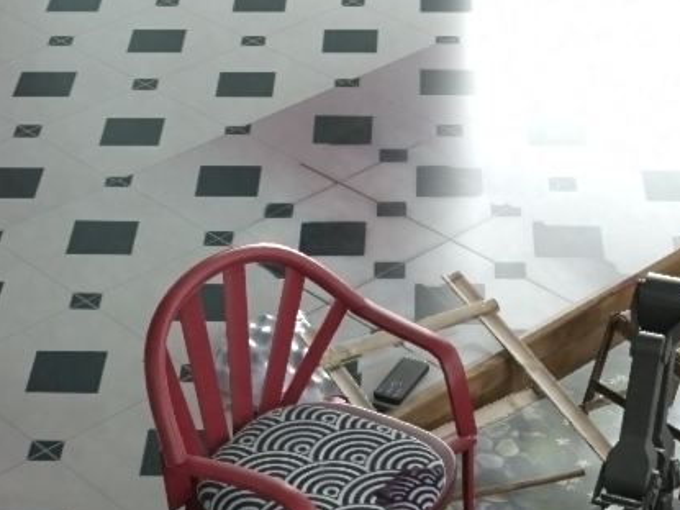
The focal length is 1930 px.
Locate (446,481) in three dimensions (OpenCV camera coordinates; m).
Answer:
(0.148, 0.314, 2.664)

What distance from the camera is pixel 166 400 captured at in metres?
2.496

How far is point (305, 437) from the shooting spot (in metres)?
2.669

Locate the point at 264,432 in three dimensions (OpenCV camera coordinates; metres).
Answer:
(-0.105, 0.247, 2.682)

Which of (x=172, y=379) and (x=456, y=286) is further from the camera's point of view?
(x=456, y=286)

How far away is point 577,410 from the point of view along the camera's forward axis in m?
3.163

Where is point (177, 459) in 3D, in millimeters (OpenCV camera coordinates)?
(-211, 266, 2492)

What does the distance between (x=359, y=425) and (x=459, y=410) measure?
15.1cm

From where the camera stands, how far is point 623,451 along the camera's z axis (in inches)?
102.87

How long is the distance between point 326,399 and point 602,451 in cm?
52.9

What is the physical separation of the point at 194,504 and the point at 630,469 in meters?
0.597

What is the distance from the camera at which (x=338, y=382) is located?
3076mm

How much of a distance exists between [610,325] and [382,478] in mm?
704

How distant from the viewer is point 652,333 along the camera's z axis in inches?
102.25

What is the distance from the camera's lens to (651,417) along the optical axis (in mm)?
2598

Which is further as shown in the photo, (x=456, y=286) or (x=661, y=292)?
(x=456, y=286)

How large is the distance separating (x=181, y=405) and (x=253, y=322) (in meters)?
0.699

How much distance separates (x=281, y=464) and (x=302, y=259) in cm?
30.7

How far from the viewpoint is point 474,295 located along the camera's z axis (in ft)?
10.768

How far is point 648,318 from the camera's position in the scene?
2638 millimetres
